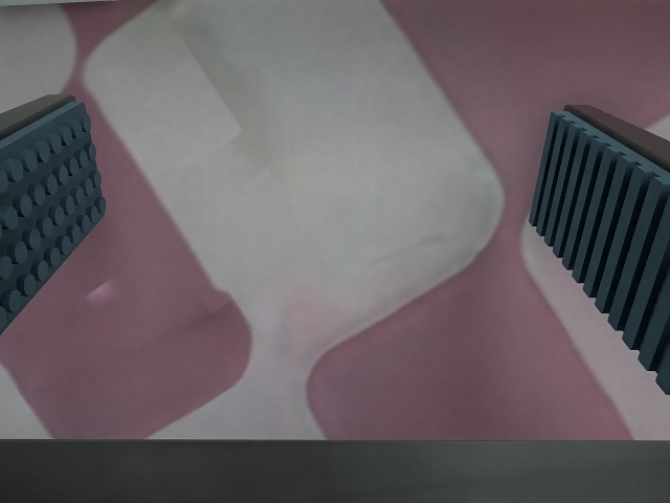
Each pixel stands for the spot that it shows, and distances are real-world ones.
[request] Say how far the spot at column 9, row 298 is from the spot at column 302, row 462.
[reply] A straight line from the spot at column 9, row 298 to the spot at column 302, row 462 would be 0.06 meters long.
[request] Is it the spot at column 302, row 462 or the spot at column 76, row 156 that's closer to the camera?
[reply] Of the spot at column 302, row 462 and the spot at column 76, row 156, nearest the camera position is the spot at column 302, row 462.
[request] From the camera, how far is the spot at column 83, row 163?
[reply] The camera is separated from the spot at column 83, row 163 by 0.09 meters.
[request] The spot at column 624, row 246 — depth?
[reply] Relative to the camera, the spot at column 624, row 246 sits at a depth of 0.07 meters.
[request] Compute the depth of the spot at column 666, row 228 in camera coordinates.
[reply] From the lens, the spot at column 666, row 228 is about 0.07 meters away.
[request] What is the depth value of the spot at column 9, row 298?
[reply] Relative to the camera, the spot at column 9, row 298 sits at a depth of 0.07 meters.
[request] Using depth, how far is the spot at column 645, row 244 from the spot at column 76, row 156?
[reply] distance from the spot at column 645, row 244 to the spot at column 76, row 156 is roughly 0.09 meters
